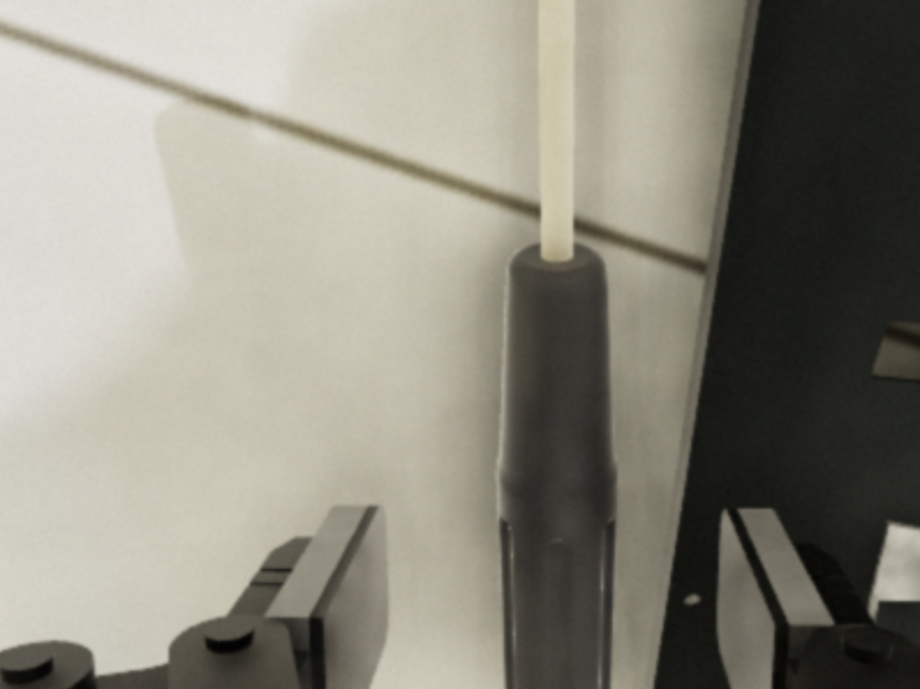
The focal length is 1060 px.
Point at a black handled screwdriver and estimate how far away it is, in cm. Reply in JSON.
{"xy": [572, 417], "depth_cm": 14.2}
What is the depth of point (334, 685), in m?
0.122
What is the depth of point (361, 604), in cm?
13.7
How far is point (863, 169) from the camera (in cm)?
14.3
